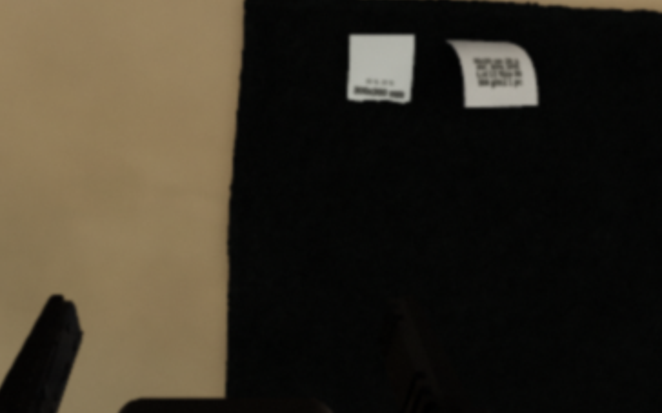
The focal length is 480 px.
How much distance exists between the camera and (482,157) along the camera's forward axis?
1.015ft

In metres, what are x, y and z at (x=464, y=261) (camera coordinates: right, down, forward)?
(0.077, 0.035, 0.310)

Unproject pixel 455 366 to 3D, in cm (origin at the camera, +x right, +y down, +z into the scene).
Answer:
(7.5, 10.1, 31.2)

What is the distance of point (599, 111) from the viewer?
0.32 meters

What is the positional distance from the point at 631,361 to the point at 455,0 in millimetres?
242

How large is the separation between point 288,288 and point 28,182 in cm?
16.9

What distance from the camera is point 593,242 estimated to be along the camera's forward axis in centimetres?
32.4

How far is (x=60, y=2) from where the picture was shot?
0.870 feet

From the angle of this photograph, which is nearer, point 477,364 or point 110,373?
point 110,373

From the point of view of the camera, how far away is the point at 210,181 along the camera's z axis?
11.16 inches

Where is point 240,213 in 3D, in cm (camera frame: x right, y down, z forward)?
(-5.5, 0.5, 28.5)

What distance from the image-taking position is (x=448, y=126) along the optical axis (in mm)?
305

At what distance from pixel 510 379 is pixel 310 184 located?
0.576 feet

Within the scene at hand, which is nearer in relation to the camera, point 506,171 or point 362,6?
point 362,6

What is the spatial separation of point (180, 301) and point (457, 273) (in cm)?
16.9

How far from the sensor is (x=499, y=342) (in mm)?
316

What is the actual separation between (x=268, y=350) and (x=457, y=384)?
0.20 meters

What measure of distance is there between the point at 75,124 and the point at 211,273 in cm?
11.9

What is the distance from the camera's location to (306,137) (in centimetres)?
29.0

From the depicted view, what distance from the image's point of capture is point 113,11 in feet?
0.89
